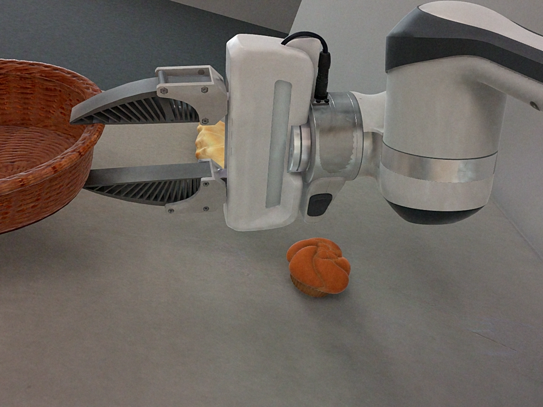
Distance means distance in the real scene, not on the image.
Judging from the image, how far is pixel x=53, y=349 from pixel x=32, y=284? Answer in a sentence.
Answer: The distance separating pixel x=53, y=349 and pixel x=32, y=284 is roughly 0.079 meters.
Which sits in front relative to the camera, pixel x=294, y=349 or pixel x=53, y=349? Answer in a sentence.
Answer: In the depth comparison of pixel x=294, y=349 and pixel x=53, y=349, the closer one is pixel x=53, y=349.
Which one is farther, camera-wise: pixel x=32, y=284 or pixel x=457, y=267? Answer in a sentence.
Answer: Between pixel x=32, y=284 and pixel x=457, y=267, the object deeper in the scene is pixel x=457, y=267.
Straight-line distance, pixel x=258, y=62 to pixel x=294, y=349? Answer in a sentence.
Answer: In the real scene, pixel x=258, y=62 and pixel x=294, y=349 are separated by 0.301 meters, point to point.
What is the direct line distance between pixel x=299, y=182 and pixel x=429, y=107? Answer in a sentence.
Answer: The 3D distance between pixel x=299, y=182 and pixel x=429, y=107 comes to 0.162 meters.
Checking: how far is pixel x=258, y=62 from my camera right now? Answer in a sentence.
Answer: The camera sees pixel x=258, y=62 at a depth of 0.469 meters.
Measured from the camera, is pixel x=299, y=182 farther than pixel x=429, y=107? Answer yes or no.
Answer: yes
